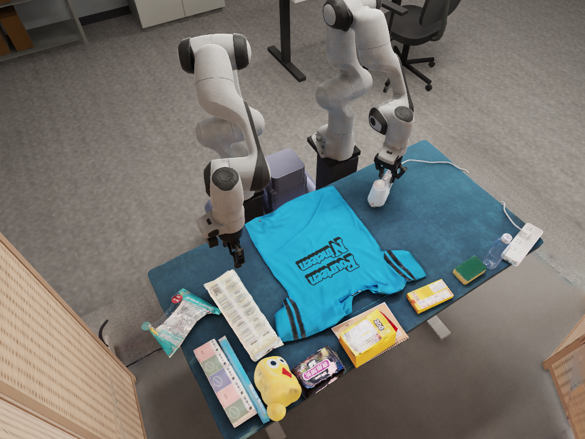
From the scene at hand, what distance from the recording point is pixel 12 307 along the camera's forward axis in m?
1.087

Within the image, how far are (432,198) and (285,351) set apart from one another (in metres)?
0.911

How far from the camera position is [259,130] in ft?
5.104

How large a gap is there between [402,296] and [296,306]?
38.3 cm

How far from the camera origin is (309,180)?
2.444 meters

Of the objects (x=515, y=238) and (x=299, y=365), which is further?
(x=515, y=238)

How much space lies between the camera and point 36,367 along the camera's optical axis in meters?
1.102

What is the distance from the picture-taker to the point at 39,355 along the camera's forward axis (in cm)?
114.4

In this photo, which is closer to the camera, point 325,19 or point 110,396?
point 325,19

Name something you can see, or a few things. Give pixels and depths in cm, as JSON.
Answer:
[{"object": "yellow flat box", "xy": [433, 295], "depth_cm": 149.9}, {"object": "yellow package", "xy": [359, 338], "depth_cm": 134.9}, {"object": "black package", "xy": [321, 375], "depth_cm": 131.1}]

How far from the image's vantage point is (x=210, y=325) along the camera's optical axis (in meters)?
1.462

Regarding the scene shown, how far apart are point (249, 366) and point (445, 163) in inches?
49.07

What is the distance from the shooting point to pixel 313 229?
1703 millimetres

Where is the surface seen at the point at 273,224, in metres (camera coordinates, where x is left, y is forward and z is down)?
(0.078, 1.717, 0.020)

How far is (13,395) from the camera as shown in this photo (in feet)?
3.054

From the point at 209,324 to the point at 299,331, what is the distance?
0.313 m

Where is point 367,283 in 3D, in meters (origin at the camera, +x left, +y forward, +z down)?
(-0.273, 1.538, 0.233)

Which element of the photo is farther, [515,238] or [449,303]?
[515,238]
